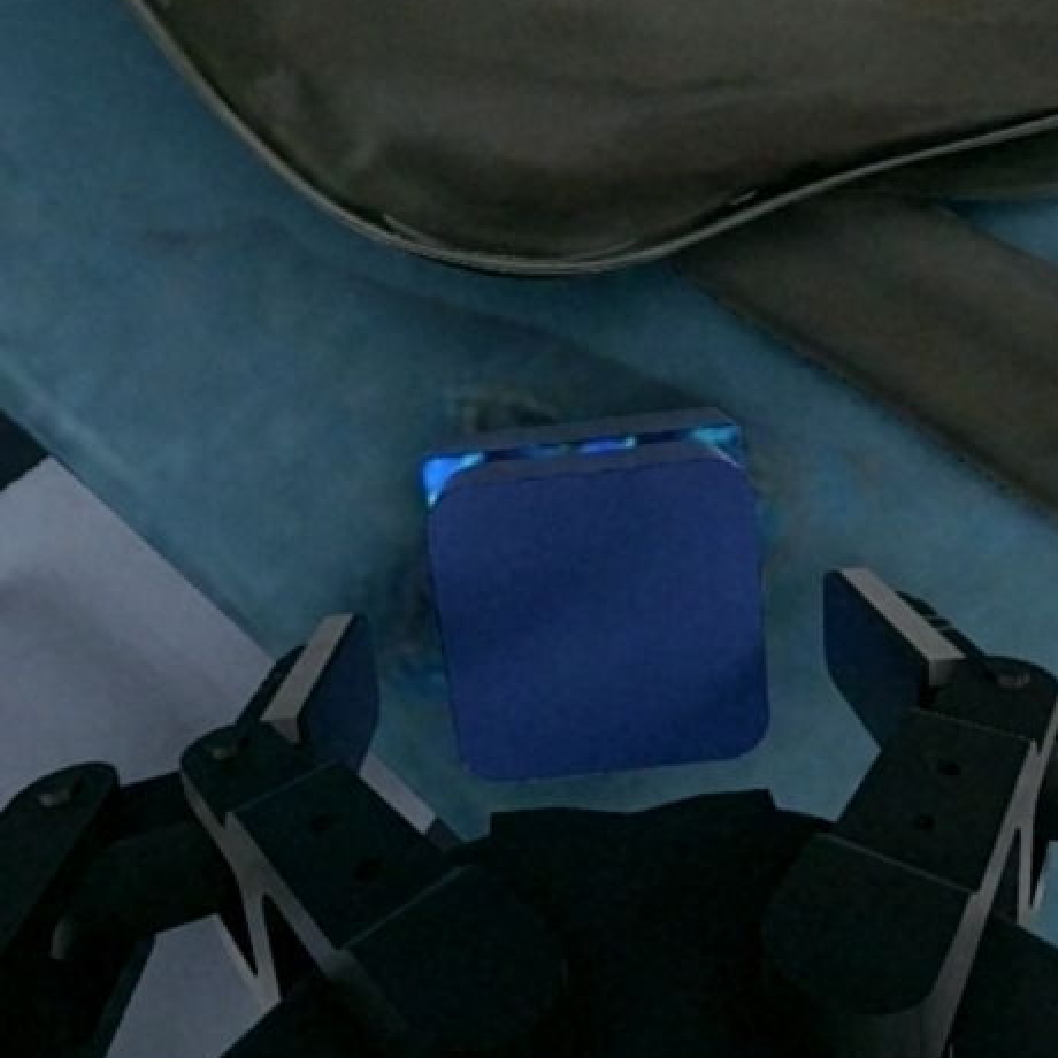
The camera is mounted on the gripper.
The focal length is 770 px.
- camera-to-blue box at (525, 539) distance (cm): 13.8
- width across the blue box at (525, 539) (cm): 5.9
